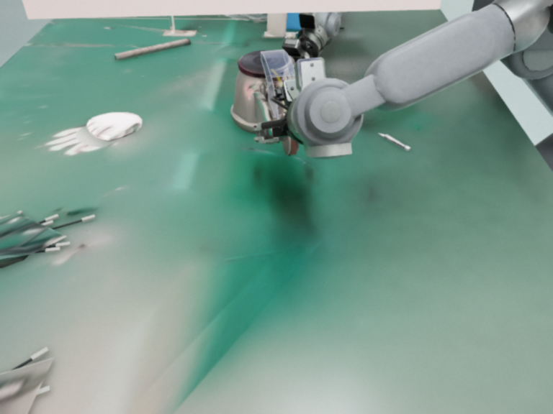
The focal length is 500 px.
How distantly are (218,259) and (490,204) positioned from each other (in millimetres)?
502

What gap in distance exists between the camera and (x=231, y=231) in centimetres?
85.9

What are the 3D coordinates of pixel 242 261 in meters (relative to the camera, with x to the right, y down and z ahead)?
(-0.055, 0.088, 0.802)

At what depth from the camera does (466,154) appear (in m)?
1.040

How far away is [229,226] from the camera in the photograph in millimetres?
868

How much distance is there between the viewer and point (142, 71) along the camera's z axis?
53.38 inches

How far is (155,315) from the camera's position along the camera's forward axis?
72.0 centimetres

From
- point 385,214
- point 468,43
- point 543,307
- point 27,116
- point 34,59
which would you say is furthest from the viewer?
point 34,59

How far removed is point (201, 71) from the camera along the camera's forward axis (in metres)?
1.355

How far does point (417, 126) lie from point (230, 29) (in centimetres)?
76.2

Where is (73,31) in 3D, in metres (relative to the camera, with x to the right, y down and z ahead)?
(-0.644, -0.557, 1.588)

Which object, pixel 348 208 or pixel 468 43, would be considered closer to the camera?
pixel 468 43

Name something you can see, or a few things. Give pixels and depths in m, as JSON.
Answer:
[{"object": "post", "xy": [273, 25], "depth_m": 1.534}, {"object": "metal bar", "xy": [150, 50], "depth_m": 1.445}, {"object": "white glove", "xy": [126, 121], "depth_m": 1.106}]

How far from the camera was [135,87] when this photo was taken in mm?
1283

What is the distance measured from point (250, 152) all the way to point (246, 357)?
0.494 m

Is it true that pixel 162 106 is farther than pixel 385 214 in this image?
Yes

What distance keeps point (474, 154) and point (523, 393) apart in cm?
54.5

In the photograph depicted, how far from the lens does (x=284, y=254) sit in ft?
2.672
